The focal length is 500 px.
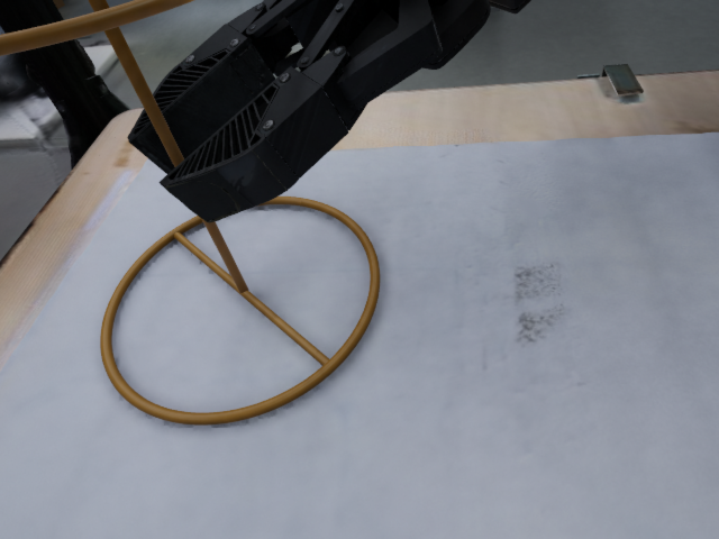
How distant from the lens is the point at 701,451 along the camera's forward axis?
19.5cm

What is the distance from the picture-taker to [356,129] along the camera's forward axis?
42.9cm

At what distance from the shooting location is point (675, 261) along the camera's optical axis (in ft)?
0.851

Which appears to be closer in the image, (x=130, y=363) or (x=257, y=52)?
(x=257, y=52)

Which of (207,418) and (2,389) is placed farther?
(2,389)

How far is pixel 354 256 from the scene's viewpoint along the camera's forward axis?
11.73 inches

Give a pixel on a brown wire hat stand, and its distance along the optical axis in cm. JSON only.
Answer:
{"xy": [145, 404], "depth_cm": 24.6}

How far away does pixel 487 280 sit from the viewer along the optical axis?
0.887 ft

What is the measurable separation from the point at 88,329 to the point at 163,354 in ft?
0.181

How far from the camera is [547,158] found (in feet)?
1.091

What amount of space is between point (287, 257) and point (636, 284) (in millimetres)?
197

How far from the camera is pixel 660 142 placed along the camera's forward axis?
0.327 metres

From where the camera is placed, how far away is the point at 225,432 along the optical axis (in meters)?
0.235

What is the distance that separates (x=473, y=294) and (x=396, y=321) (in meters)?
0.045

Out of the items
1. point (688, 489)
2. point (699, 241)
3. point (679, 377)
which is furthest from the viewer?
point (699, 241)

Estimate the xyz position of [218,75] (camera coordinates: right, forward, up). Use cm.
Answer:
(-6.3, 22.6, 8.7)

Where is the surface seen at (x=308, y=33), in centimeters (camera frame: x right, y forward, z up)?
(-2.4, 23.3, 11.0)

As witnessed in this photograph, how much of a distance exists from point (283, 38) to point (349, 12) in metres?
0.049
